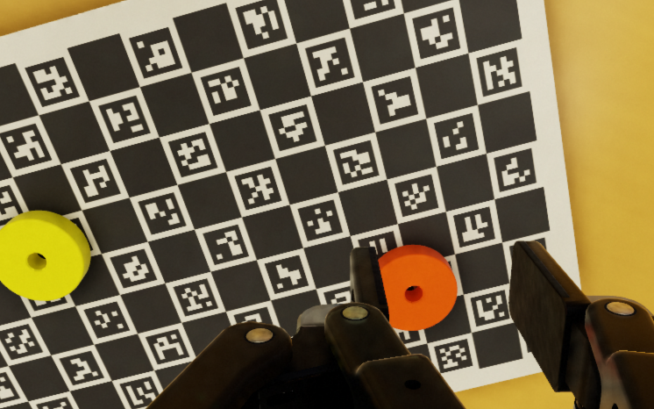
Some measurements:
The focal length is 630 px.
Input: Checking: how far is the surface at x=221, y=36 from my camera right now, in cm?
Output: 22.8
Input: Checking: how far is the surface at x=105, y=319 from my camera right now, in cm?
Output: 27.1
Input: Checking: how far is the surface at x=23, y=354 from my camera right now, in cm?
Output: 27.7
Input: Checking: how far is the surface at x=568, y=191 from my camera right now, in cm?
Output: 25.6
